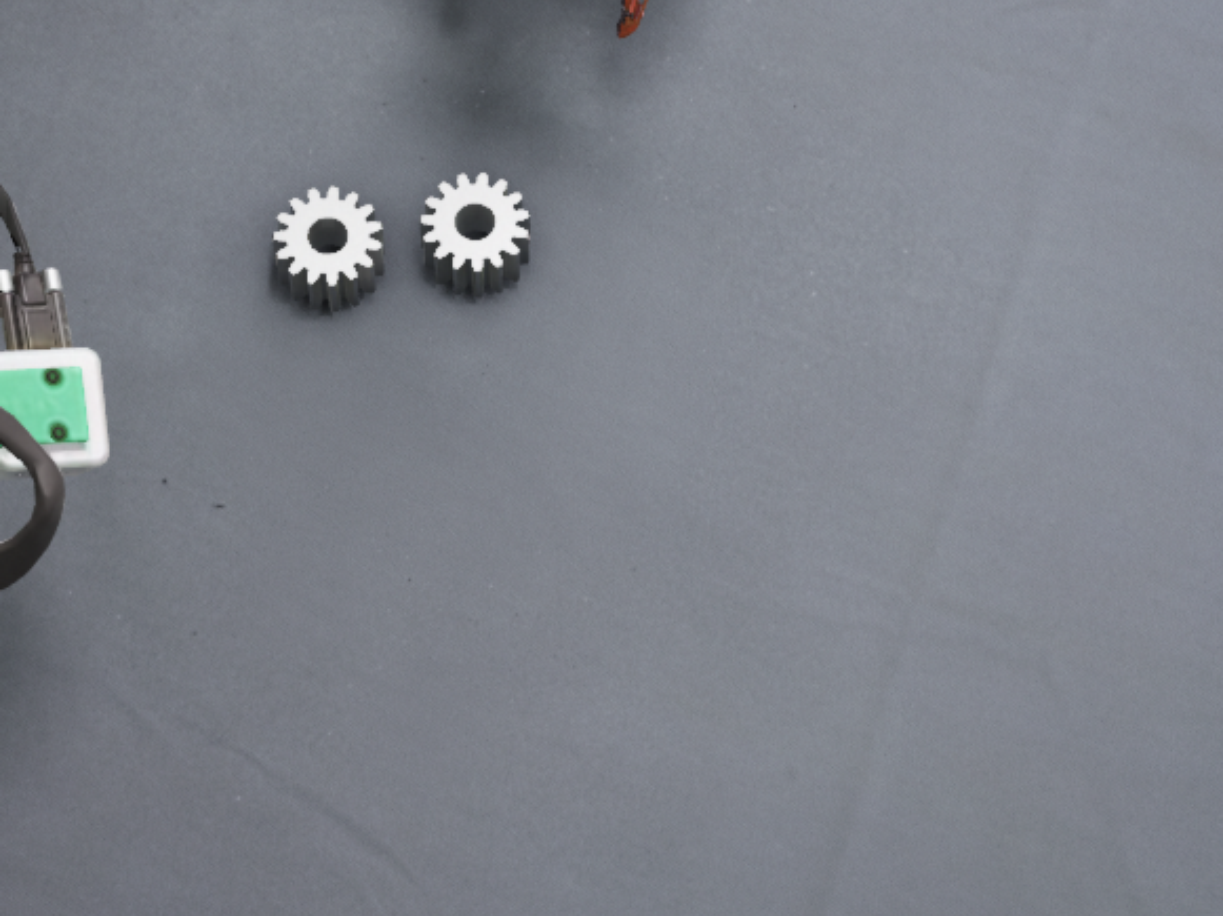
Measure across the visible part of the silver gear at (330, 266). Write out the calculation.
True size ≈ 4.3 cm
Edges: (324, 200), (335, 311)
Size in the image = √((335 - 324)² + (311 - 200)²) = 112 px
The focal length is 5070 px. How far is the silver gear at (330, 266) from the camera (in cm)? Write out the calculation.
Distance from the camera = focal length · true size / size in the image = 5070 · 4.3 / 112 = 194.7 cm
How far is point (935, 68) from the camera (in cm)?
201.0
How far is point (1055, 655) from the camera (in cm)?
191.7
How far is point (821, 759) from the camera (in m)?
1.90
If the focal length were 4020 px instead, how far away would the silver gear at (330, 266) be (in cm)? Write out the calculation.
Distance from the camera = focal length · true size / size in the image = 4020 · 4.3 / 112 = 154.3 cm
